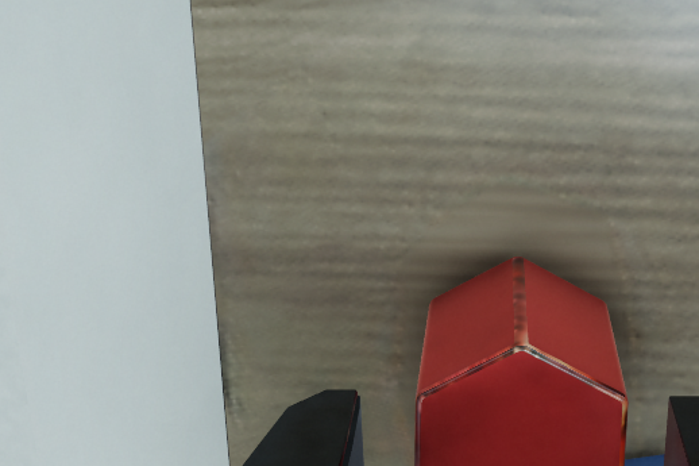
### Is the fingertip distance to point <366, 208> shorter than 8cm?
yes

